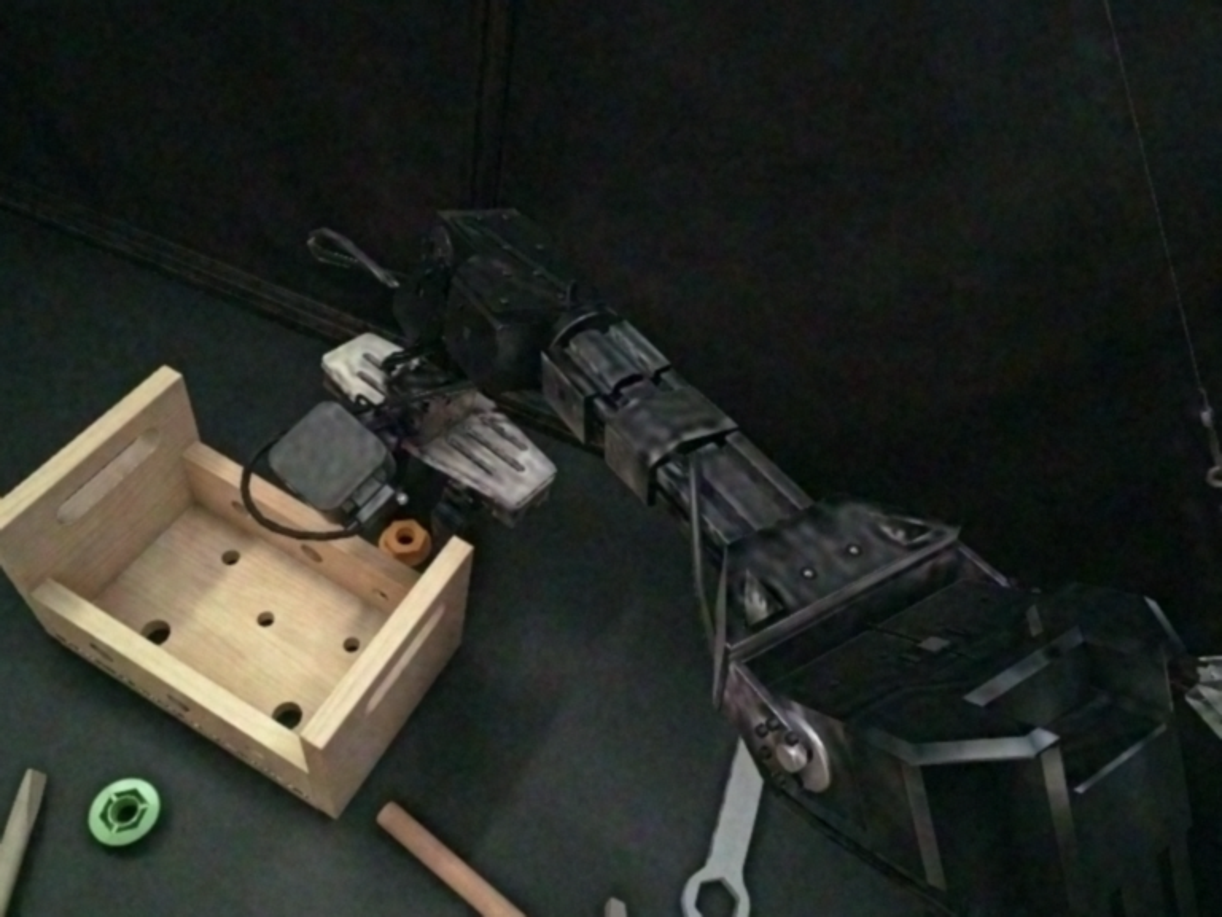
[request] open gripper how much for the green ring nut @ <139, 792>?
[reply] 3 cm
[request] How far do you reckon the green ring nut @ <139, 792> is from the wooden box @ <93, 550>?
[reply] 13 cm
